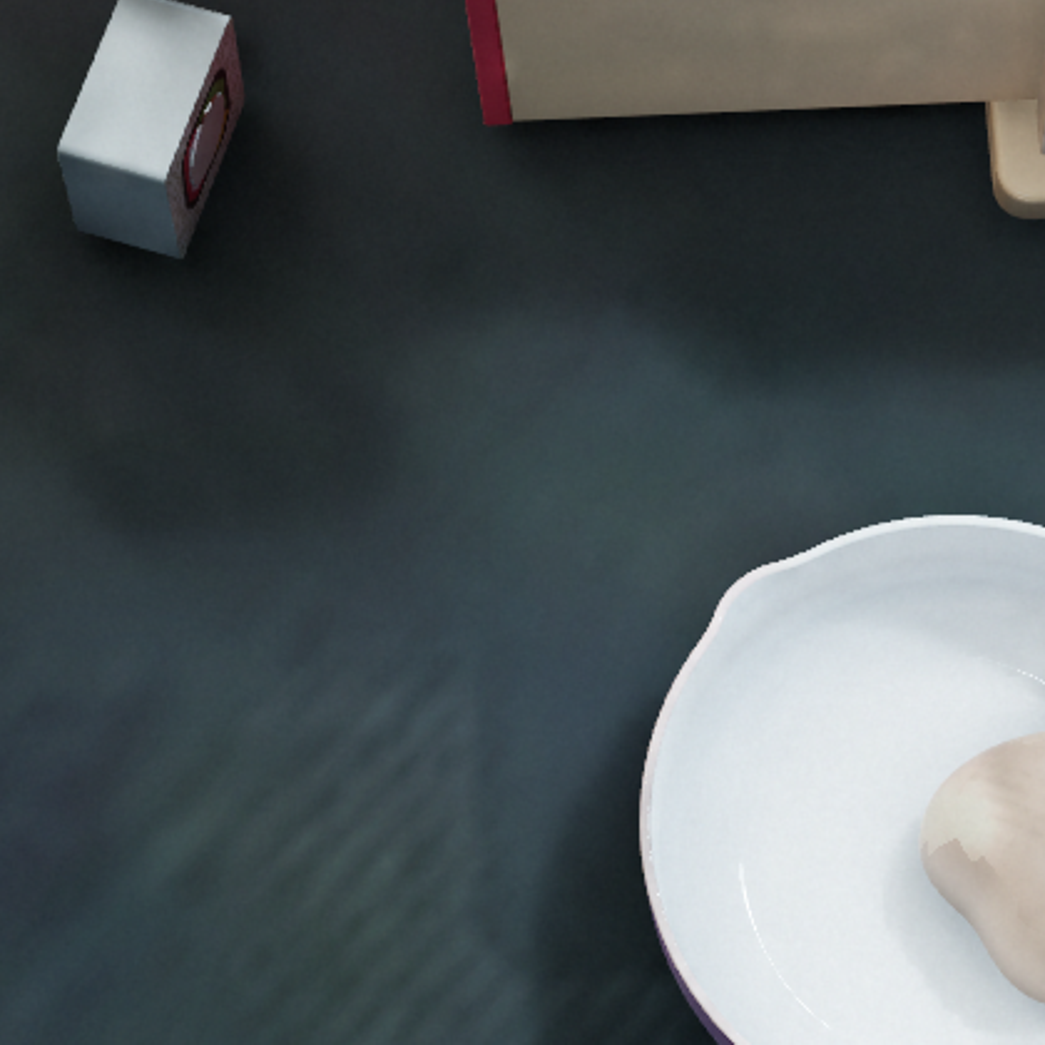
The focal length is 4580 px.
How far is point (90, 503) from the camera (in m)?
0.858
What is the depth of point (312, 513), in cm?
86.1
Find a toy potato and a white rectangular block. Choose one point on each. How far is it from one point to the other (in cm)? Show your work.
Toy potato: pixel (996, 837), depth ~ 81.4 cm
White rectangular block: pixel (165, 55), depth ~ 86.0 cm
Offset across the image ~ 21.0 cm
Depth offset = 86.0 - 81.4 = 4.6 cm
Total distance = sqrt(offset across the image**2 + depth offset**2) = sqrt(21.0**2 + 4.6**2) = 21.5 cm
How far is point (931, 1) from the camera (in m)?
0.859
